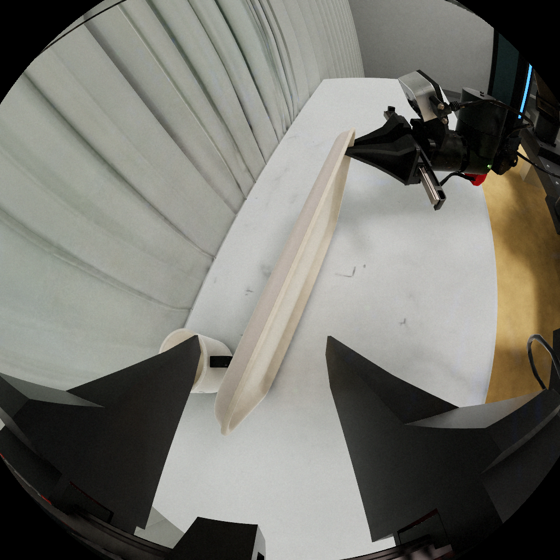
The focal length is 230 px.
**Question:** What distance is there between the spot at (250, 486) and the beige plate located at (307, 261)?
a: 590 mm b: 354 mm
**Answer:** b

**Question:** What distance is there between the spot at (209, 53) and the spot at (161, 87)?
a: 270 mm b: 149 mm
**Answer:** b

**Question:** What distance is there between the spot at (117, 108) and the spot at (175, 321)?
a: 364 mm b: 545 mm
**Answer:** a

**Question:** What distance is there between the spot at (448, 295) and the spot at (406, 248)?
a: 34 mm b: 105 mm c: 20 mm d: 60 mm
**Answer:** b

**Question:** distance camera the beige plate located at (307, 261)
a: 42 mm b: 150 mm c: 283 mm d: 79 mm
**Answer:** c

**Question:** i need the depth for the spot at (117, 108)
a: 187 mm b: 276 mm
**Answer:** a

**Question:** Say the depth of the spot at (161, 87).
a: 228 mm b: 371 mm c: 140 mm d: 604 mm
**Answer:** a

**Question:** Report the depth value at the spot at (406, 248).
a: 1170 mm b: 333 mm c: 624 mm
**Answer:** b

